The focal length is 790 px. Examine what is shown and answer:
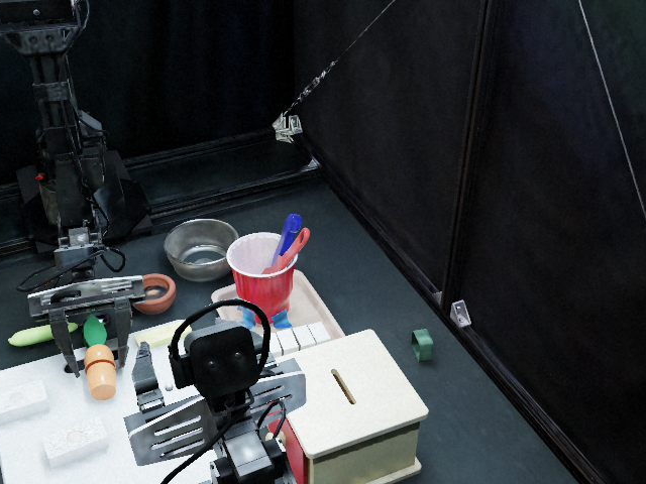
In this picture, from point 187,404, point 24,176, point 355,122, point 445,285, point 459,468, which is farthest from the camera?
point 24,176

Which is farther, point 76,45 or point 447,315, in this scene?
point 76,45

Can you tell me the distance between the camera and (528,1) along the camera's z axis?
85.1 cm

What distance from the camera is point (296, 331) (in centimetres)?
110.1

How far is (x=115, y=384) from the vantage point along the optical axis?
40.78 inches

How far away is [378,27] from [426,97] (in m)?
0.154

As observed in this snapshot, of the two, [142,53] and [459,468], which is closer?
[459,468]

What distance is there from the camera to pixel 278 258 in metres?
1.119

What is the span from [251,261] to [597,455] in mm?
541

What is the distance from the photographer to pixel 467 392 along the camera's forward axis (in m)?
1.067

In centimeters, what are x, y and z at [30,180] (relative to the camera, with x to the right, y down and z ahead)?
(-52.0, -10.9, 142.4)

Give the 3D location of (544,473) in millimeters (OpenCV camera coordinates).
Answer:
(271, 284, 965)

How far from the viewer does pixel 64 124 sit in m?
1.074

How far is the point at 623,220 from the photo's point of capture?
2.633ft

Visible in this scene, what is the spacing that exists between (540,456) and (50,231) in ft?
2.731

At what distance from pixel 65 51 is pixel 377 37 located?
0.447 m

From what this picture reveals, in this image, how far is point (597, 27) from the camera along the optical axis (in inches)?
30.23
